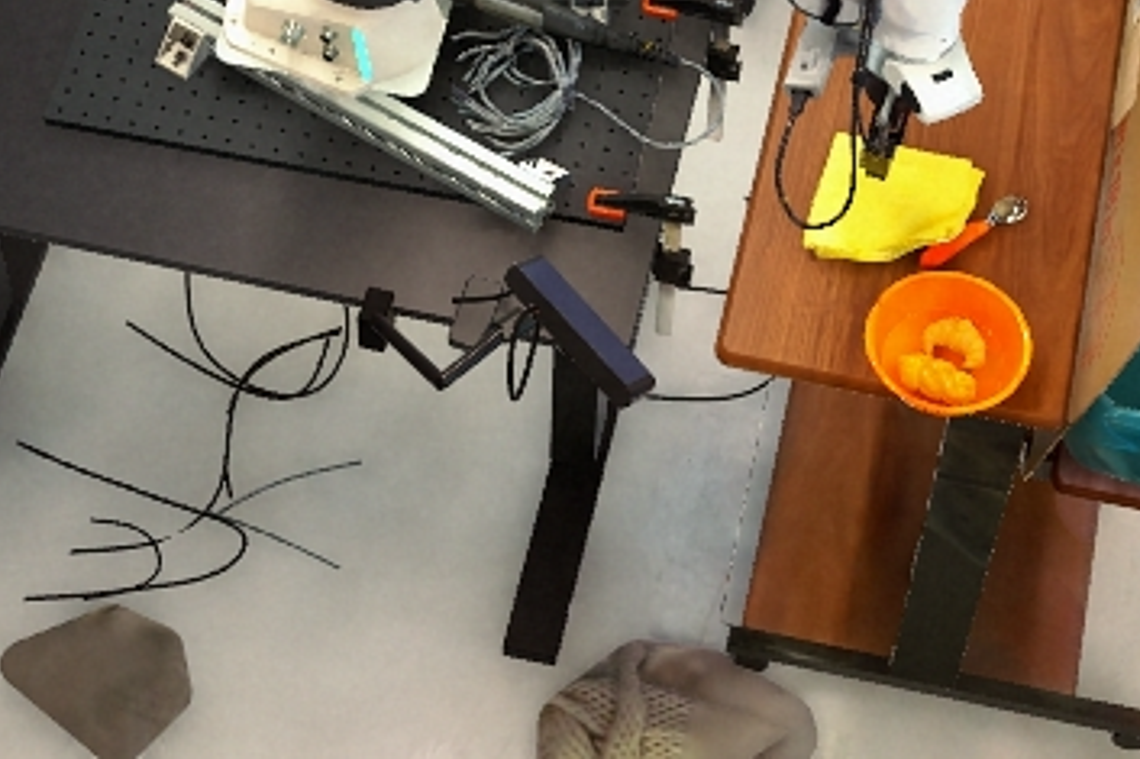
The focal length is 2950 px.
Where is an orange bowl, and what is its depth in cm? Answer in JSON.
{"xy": [899, 314], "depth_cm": 291.8}
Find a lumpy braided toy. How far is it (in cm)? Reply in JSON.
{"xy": [928, 376], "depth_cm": 285.9}
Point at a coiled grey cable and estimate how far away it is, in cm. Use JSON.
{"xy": [557, 108], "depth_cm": 303.2}
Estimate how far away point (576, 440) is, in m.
3.602
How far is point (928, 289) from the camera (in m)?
2.918
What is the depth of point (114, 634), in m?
3.488
